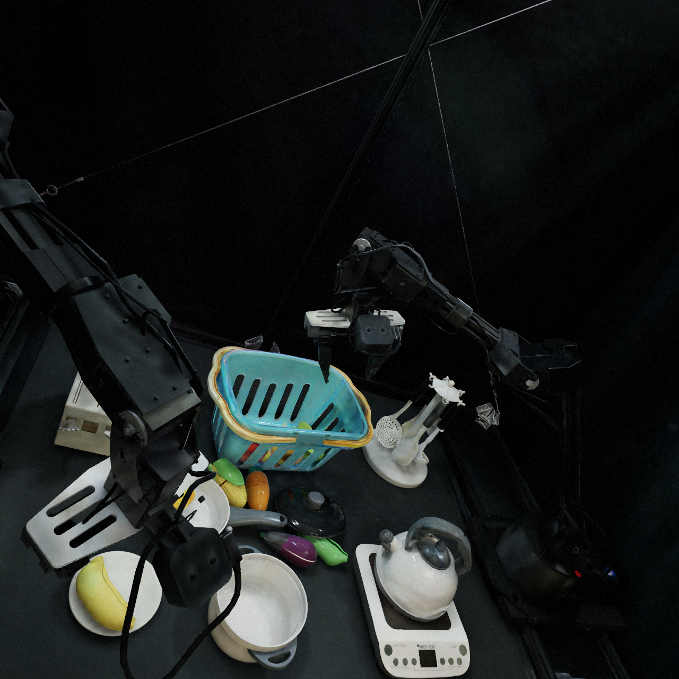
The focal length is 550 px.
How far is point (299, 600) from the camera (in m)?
0.69
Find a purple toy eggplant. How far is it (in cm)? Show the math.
Location: (305, 551)
Endpoints: (267, 532), (316, 560)
Span in the image = √((316 − 267)² + (560 − 532)²) = 56 px
True span ≈ 8.0 cm
Distance from the camera = focal length × true span / span in the image = 550 × 8.0 / 56 = 78.6 cm
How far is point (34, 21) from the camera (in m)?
0.74
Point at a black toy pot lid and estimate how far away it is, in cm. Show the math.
Location: (318, 519)
Endpoints: (276, 495), (344, 529)
Span in the image = √((344 − 276)² + (529 − 495)²) = 76 px
True span ≈ 11.6 cm
Distance from the camera = focal length × true span / span in the image = 550 × 11.6 / 76 = 83.9 cm
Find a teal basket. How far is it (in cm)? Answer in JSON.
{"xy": [237, 426], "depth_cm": 76.5}
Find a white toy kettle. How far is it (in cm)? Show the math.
Location: (409, 584)
Endpoints: (393, 606), (443, 519)
Span in the image = √((443 − 393)² + (606 − 519)²) = 100 px
True span ≈ 14.0 cm
Distance from the camera = focal length × true span / span in the image = 550 × 14.0 / 100 = 77.0 cm
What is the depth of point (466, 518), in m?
1.04
